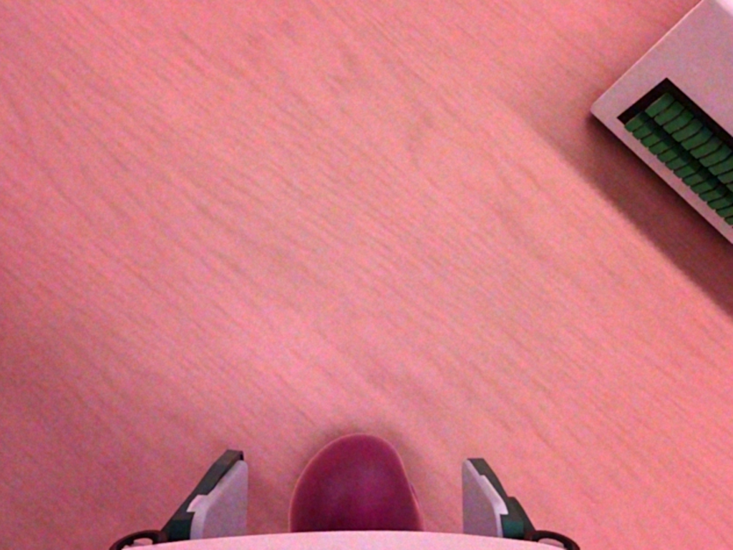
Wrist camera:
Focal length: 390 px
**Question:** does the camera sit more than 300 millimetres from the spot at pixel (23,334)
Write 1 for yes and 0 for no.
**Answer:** 0

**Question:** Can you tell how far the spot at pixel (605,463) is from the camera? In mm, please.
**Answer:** Depth: 180 millimetres.

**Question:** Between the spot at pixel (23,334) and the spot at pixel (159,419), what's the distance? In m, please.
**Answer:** I'd say 0.079 metres.

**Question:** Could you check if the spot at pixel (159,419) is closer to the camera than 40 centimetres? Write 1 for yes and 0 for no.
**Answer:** 1

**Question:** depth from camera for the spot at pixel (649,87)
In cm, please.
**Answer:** Its depth is about 16.1 centimetres.

